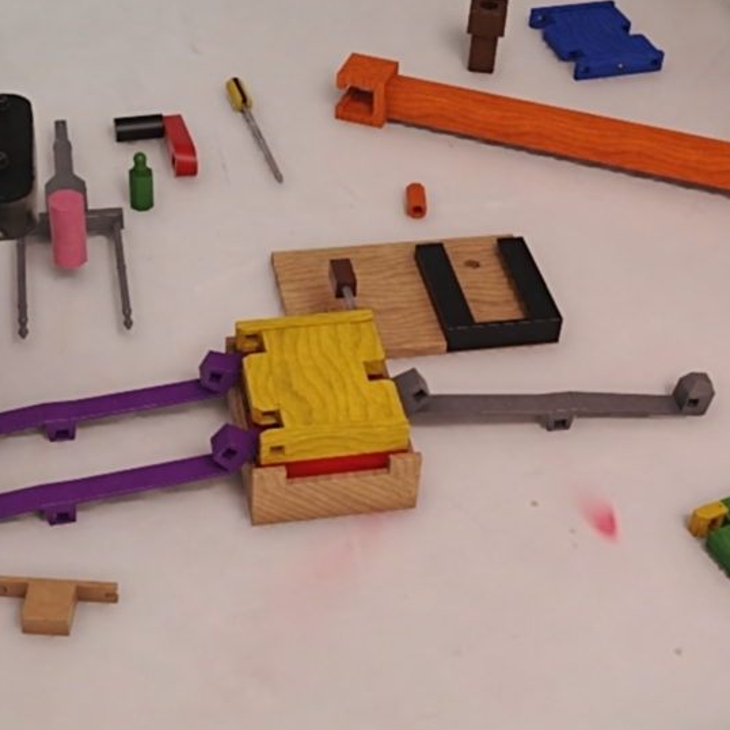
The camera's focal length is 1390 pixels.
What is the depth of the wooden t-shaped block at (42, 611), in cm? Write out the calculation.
True size ≈ 2.4 cm
Edge pixels: (41, 634), (44, 578)
Size in pixels = √((44 - 41)² + (634 - 578)²) = 56 px
Depth = focal length × true size / size in pixels = 1390 × 2.4 / 56 = 59.6 cm
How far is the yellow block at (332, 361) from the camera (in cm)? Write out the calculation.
True size ≈ 6.9 cm
Edge pixels: (244, 380), (382, 351)
Size in pixels = √((382 - 244)² + (380 - 351)²) = 141 px
Depth = focal length × true size / size in pixels = 1390 × 6.9 / 141 = 68.0 cm
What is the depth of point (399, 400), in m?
0.64
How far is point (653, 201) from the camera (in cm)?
86.9
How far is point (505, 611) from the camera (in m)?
0.61
